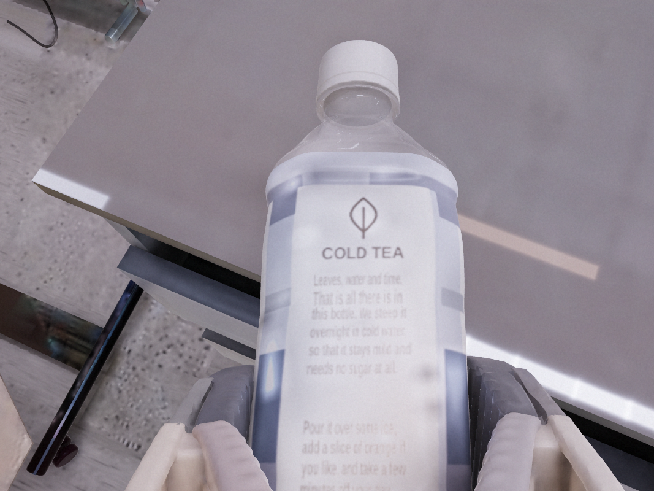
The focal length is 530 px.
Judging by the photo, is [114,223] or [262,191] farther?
[114,223]

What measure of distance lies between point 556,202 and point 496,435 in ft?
0.666

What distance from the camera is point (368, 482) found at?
12.5 cm

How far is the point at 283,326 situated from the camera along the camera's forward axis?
146 mm

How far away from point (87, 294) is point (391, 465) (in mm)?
1177

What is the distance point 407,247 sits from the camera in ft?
0.488

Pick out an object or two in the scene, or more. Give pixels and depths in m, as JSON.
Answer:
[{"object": "plastic bottle", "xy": [370, 234], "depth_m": 0.152}]

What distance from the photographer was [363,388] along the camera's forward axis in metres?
0.134

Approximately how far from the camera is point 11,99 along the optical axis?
4.486 ft

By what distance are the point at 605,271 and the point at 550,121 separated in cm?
9.1

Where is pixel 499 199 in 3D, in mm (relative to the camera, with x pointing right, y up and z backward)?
(92, 25, -280)

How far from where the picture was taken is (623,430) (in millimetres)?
244

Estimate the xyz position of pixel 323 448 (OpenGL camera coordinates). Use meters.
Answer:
(-0.001, -0.049, -0.129)

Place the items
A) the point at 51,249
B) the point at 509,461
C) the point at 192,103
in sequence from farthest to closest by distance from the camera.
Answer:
the point at 51,249 > the point at 192,103 > the point at 509,461

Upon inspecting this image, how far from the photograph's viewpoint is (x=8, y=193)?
127.0 cm

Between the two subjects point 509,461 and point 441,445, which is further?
point 441,445

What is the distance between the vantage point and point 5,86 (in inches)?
54.43

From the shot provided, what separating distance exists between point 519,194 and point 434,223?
147 mm
